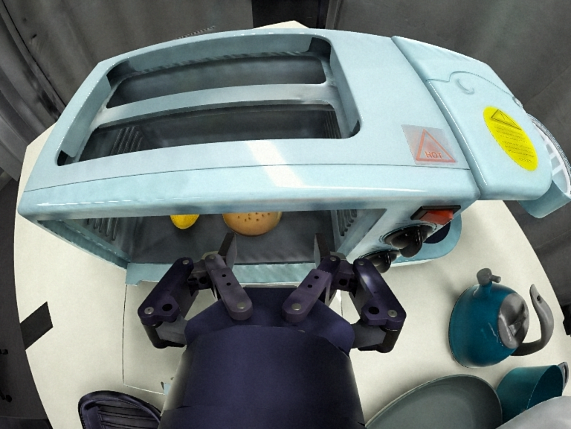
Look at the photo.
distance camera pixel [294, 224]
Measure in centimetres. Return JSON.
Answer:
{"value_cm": 27.1}
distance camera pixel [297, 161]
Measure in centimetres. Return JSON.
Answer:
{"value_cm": 11.4}
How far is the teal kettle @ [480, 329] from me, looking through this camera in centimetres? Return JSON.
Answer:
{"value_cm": 20.6}
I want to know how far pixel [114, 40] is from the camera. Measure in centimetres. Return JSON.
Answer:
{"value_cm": 97.1}
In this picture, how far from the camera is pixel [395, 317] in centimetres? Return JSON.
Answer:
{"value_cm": 10.5}
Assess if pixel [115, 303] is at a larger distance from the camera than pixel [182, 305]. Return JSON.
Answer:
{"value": true}
